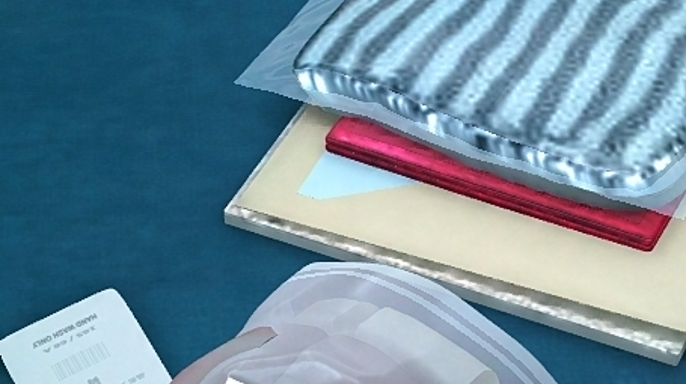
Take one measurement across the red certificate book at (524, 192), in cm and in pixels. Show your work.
Real size ≈ 15.9 cm
Opposite edges: (328, 131), (661, 235)
Apparent size = sqrt((661 - 328)^2 + (235 - 131)^2) = 349 px
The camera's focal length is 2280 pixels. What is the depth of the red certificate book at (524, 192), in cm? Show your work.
Depth = focal length * real size / apparent size = 2280 * 15.9 / 349 = 103.9 cm
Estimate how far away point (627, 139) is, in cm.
99.8
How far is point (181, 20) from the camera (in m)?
1.118
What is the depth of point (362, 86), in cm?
102.2
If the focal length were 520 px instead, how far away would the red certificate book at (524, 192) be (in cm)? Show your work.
Depth = focal length * real size / apparent size = 520 * 15.9 / 349 = 23.7 cm
